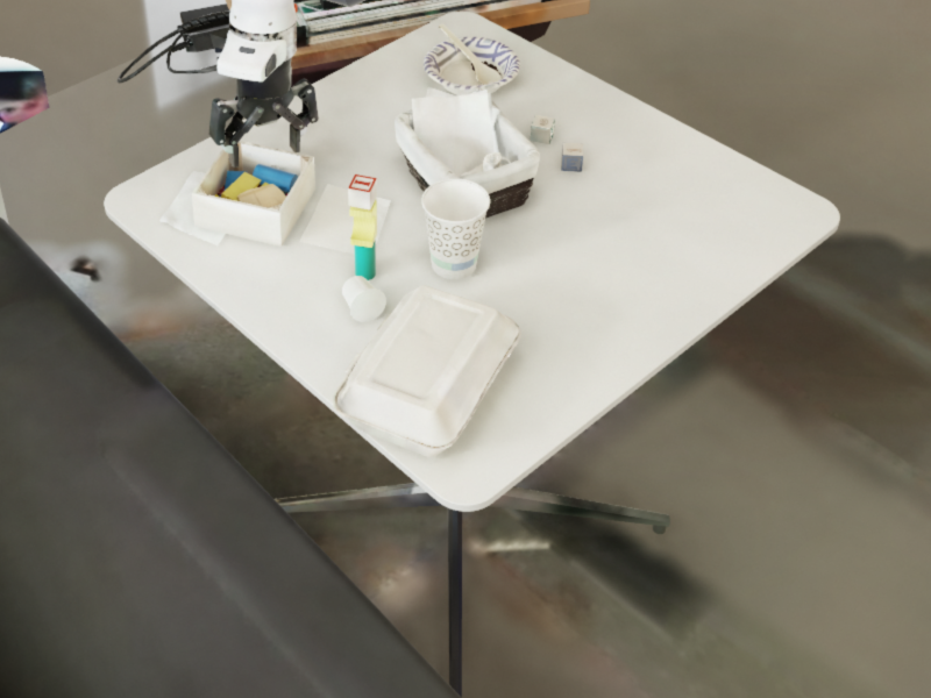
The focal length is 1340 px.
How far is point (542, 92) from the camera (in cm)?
212.1
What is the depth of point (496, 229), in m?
1.869
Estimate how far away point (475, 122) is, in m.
1.941
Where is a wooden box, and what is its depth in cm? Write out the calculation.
Location: (243, 222)
Opposite edges: (202, 179), (305, 203)
Span in pixels = sqrt((305 - 202)^2 + (203 - 179)^2) = 106 px
Real span ≈ 15.2 cm
Depth = focal length * real span / span in pixels = 1340 * 15.2 / 106 = 192.2 cm
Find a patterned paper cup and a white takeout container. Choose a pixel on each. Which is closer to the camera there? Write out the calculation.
Patterned paper cup: pixel (450, 251), depth ≈ 175.5 cm
White takeout container: pixel (389, 386), depth ≈ 155.1 cm
Depths: 155.1 < 175.5
Closer to the camera: white takeout container
